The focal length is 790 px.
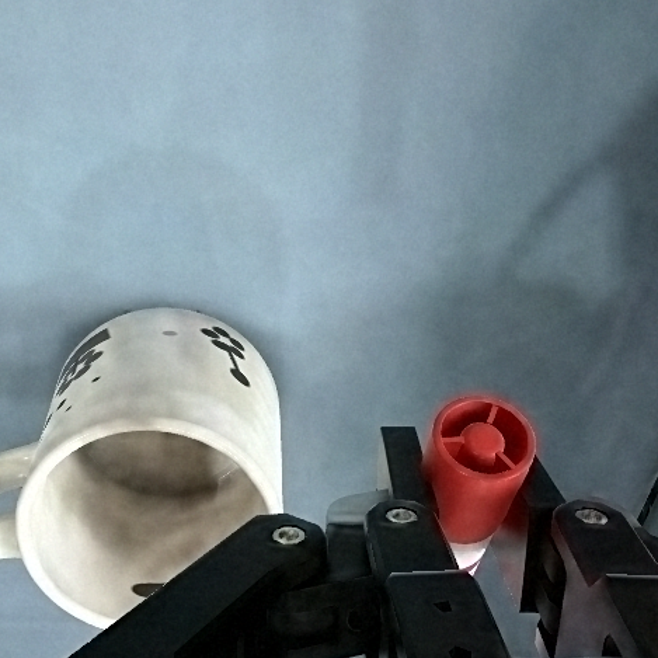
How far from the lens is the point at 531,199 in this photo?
0.334 metres

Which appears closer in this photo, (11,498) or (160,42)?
(160,42)

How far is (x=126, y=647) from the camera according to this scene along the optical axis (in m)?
0.092

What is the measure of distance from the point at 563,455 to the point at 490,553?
6.3 centimetres

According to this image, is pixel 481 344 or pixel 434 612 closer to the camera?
pixel 434 612

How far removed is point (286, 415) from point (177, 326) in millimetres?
75

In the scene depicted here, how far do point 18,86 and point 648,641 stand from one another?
0.284 meters

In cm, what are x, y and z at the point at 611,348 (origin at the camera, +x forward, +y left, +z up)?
(36.3, -12.8, -0.9)

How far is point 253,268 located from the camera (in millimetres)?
333

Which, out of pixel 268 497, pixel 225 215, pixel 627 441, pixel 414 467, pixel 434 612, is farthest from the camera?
pixel 627 441

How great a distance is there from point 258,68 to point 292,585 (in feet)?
0.771

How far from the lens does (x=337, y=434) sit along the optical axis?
36.5 cm

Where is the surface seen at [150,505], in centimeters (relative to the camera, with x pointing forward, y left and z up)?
(35.0, 8.1, -8.0)

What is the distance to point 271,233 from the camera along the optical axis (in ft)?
1.077

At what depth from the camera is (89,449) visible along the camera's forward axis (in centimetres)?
34.6

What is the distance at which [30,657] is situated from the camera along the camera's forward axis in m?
0.361

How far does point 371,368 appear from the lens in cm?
35.5
